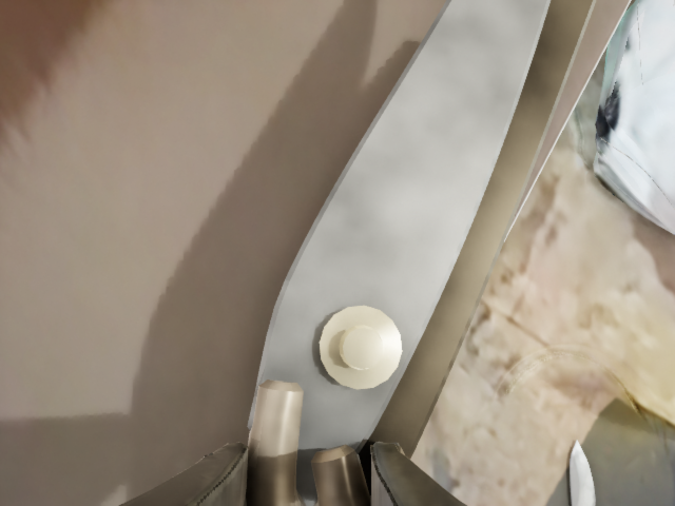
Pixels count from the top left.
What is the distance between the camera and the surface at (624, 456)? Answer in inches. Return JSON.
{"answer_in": 11.5}
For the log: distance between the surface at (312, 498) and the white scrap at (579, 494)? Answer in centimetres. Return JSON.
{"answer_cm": 25.6}
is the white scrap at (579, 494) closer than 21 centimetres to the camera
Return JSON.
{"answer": false}
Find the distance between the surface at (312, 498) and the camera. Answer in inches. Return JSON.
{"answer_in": 3.6}
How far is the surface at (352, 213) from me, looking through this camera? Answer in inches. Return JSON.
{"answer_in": 3.9}
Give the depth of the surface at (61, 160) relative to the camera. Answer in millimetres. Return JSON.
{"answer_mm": 158}
